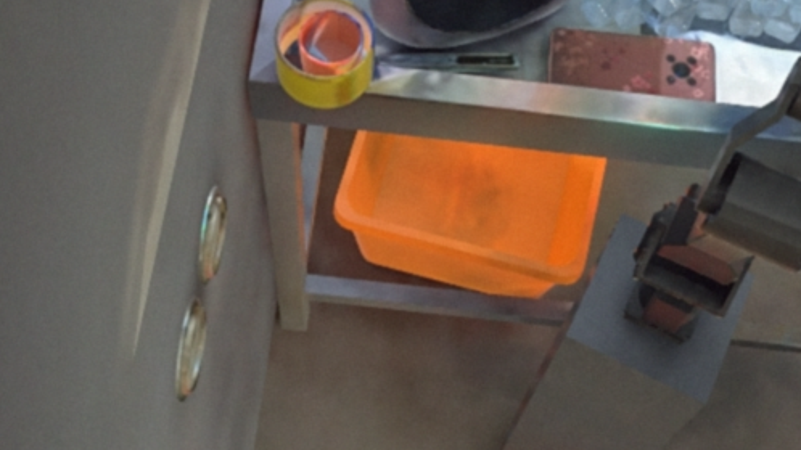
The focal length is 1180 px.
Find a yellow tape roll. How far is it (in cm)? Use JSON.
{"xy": [325, 77], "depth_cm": 107.7}
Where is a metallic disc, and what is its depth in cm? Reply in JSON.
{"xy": [188, 381], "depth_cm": 95.4}
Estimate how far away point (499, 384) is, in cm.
179.4
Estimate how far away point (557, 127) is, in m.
1.17
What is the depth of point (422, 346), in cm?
181.2
